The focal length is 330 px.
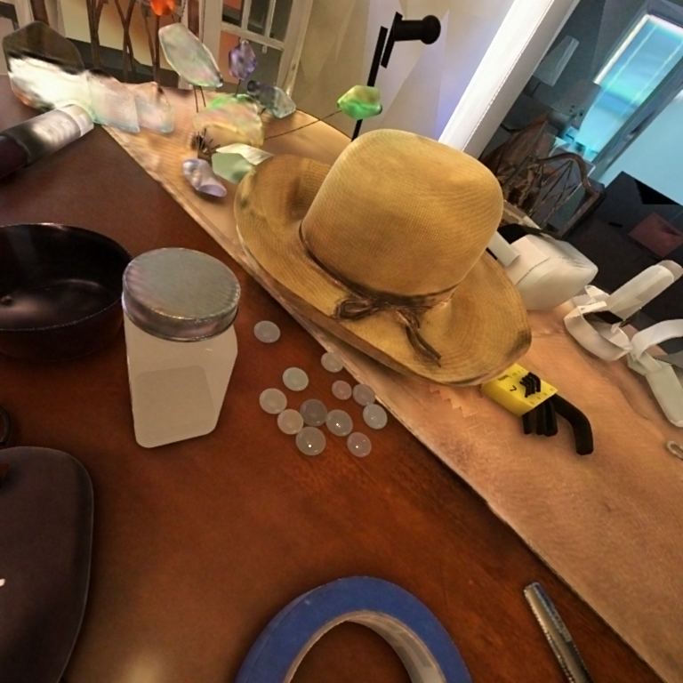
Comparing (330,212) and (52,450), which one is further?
(330,212)

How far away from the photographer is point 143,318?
0.386 ft

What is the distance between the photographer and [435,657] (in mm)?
148

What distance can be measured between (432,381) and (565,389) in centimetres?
23.8

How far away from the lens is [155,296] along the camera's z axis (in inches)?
4.66

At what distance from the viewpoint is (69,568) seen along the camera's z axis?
0.126m

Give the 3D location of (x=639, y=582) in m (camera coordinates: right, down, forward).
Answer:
(0.228, 0.184, 0.251)

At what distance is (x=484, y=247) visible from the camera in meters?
0.301

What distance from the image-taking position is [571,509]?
273 mm

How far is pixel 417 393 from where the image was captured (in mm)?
292

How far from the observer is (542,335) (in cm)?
46.3

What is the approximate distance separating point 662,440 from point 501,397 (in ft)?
0.861

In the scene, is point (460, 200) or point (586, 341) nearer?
point (460, 200)

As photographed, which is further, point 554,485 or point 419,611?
point 554,485

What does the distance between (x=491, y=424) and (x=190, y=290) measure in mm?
280

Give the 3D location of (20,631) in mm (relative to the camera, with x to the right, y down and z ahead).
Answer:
(-105, 95, 108)

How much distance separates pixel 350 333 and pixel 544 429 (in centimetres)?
21.1
